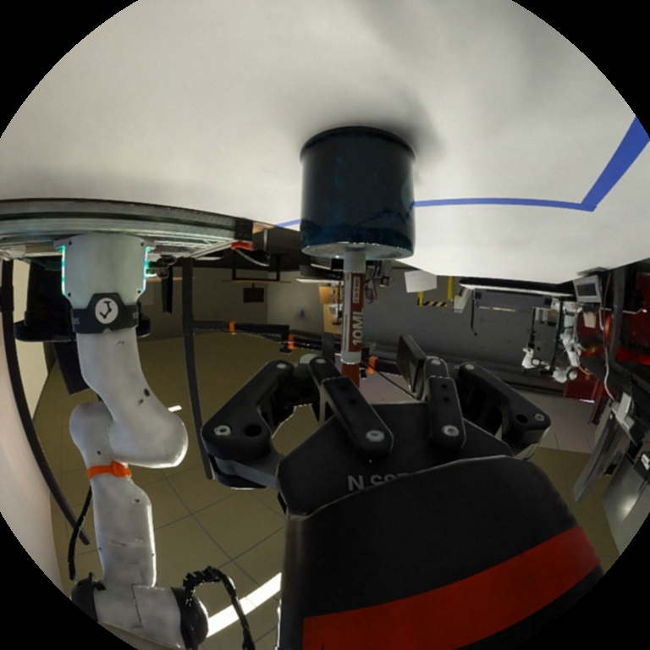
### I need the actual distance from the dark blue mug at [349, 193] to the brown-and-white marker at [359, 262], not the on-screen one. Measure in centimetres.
5.8 centimetres

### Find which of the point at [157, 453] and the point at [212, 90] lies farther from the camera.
The point at [157, 453]

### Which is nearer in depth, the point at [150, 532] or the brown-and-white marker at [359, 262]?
The brown-and-white marker at [359, 262]

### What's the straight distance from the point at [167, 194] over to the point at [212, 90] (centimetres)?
20.9 centimetres

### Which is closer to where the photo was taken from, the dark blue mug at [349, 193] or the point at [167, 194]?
The dark blue mug at [349, 193]

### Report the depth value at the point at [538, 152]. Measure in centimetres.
12.3 centimetres

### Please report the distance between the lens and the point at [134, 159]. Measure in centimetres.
15.7 centimetres

